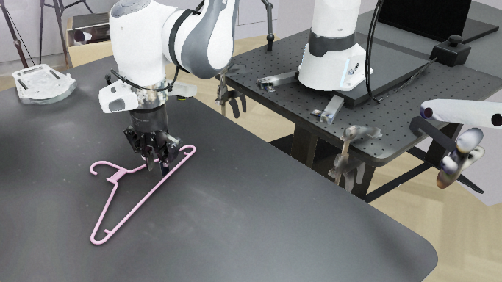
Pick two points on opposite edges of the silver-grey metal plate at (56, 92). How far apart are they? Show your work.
Actual span ≈ 17.5 cm
Edge pixels: (18, 92), (69, 76)
Span in pixels = √((69 - 18)² + (92 - 76)²) = 53 px
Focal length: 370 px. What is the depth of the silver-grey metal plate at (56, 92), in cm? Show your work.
Distance from the camera = focal length · actual span / span in pixels = 370 · 17.5 / 53 = 122.2 cm
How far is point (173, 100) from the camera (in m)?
1.203
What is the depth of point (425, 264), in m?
0.704
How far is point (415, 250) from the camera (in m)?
0.729
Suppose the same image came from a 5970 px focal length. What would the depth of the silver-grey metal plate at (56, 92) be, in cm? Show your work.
Distance from the camera = focal length · actual span / span in pixels = 5970 · 17.5 / 53 = 1971.2 cm
